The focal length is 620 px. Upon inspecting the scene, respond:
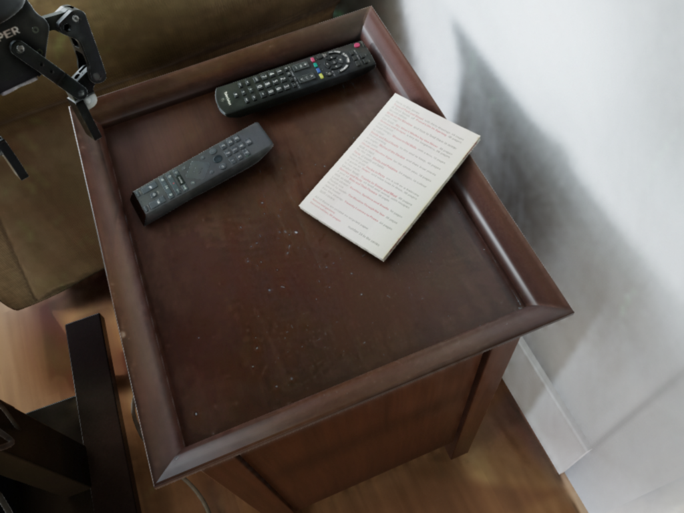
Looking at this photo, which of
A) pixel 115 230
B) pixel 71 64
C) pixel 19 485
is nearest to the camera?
pixel 115 230

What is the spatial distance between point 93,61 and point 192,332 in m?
0.285

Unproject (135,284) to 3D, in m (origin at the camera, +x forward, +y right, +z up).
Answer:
(0.667, -0.223, -0.031)

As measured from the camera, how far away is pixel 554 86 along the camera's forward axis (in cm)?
70.1

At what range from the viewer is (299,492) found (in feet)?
3.135

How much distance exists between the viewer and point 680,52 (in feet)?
1.675

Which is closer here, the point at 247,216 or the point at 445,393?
the point at 247,216

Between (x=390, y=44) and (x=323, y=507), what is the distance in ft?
2.770

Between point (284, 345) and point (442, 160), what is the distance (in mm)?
275

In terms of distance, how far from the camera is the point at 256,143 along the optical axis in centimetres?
74.1

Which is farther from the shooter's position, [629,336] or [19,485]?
[19,485]

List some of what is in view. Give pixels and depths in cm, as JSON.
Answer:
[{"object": "book", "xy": [348, 198], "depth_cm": 70.7}, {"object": "black remote", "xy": [321, 74], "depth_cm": 79.1}]

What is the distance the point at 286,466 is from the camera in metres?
0.797

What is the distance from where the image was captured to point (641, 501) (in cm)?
91.1

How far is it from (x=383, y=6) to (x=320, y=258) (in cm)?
63.1

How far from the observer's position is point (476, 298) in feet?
2.122

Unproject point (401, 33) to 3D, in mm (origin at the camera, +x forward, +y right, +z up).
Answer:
(1080, 105, 392)

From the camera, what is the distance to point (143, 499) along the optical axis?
1.202 meters
